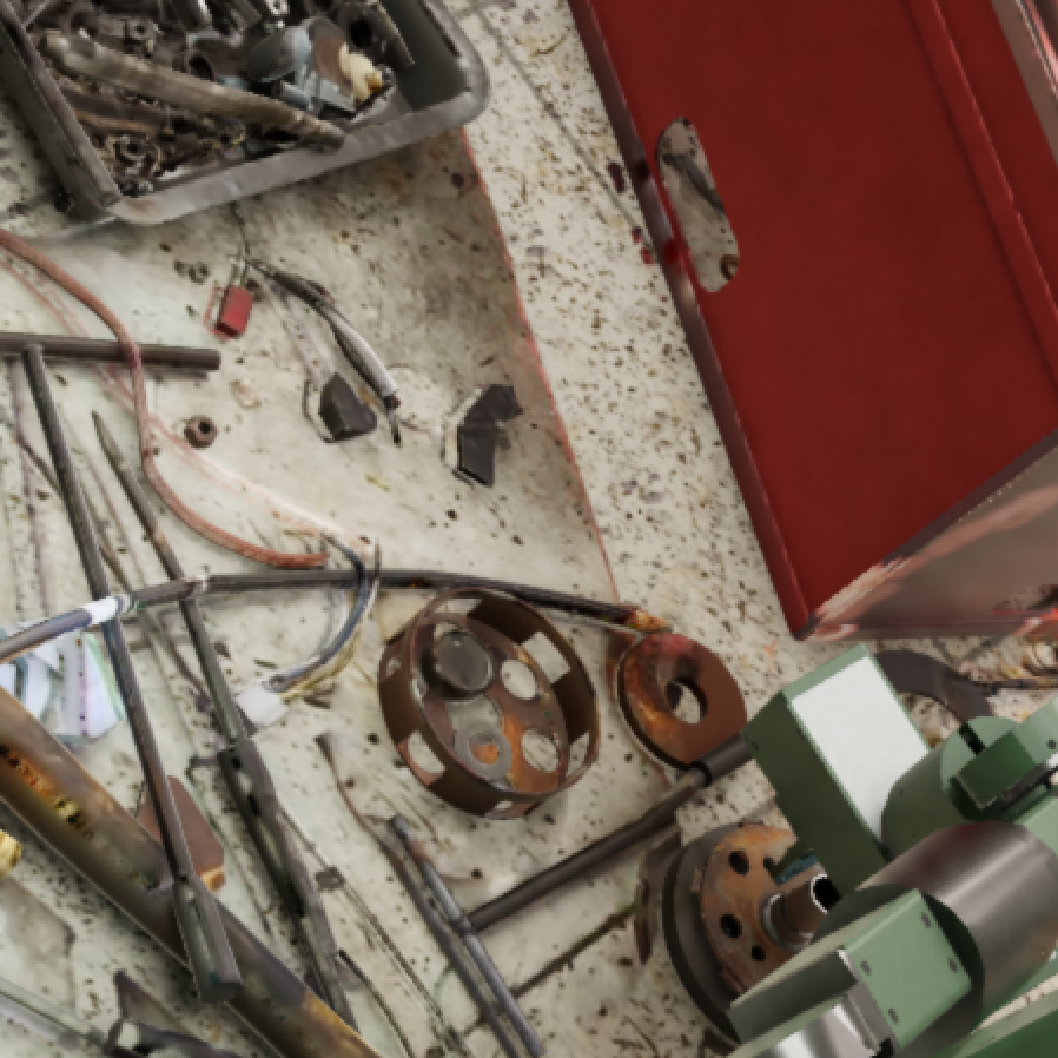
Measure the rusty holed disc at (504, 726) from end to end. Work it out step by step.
True size ≈ 10.5 cm
Endpoints: (419, 612), (557, 796)
Size in the image = √((557 - 419)² + (796 - 612)²) = 230 px
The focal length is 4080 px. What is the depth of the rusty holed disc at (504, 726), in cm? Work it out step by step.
Distance from the camera = focal length × true size / size in the image = 4080 × 10.5 / 230 = 186.3 cm
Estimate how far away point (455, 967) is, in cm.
170.6
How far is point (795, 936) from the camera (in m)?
1.789
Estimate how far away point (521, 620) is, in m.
1.799
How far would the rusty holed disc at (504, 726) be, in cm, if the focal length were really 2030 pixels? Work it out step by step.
Distance from the camera = focal length × true size / size in the image = 2030 × 10.5 / 230 = 92.7 cm
